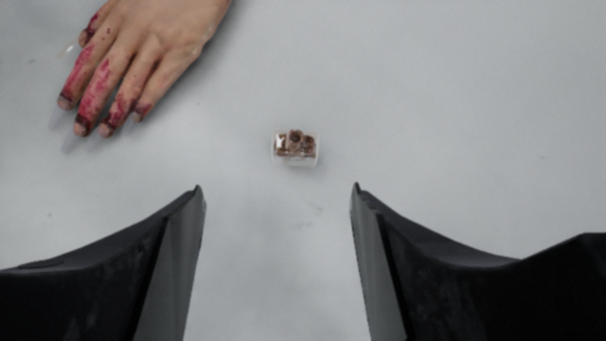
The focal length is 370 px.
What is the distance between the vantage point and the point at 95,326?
7.0 cm

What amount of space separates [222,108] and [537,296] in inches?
11.18

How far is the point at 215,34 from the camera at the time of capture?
0.317 m

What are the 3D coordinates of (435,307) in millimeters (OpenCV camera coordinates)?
(26, 27, 74)

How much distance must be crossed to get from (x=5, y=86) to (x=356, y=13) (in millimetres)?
300

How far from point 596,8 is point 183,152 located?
15.21 inches

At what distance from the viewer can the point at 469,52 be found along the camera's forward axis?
321 mm

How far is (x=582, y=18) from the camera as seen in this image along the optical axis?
0.331 metres

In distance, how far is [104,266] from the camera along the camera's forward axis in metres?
0.074

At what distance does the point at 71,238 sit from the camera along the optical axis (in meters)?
0.279

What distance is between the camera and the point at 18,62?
1.005 feet

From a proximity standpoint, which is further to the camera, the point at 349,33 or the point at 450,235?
the point at 349,33

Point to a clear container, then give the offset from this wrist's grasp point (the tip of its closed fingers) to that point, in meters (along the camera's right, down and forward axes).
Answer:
(288,140), offset (0.000, -0.026, 0.109)

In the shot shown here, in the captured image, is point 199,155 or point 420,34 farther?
point 420,34

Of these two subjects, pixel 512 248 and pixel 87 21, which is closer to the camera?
pixel 512 248

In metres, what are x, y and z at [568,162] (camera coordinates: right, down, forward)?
(0.218, -0.007, 0.303)

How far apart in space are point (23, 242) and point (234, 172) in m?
0.165

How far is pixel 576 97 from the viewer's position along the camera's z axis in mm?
315
